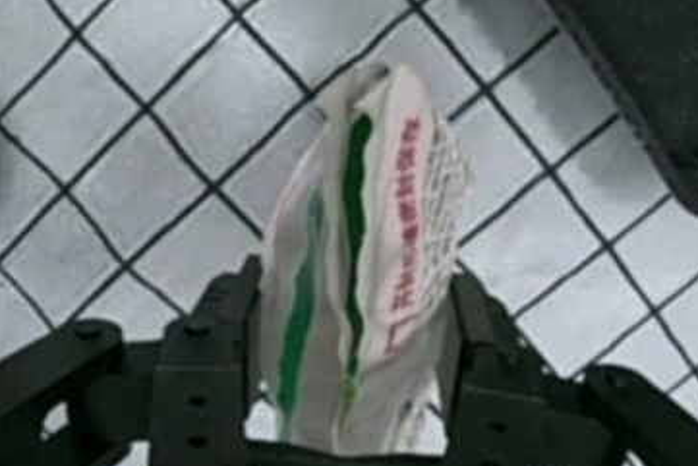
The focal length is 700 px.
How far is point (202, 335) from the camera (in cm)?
11.4
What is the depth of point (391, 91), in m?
0.10
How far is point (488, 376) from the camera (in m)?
0.11
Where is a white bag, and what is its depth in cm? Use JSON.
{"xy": [391, 265], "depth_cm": 10.1}
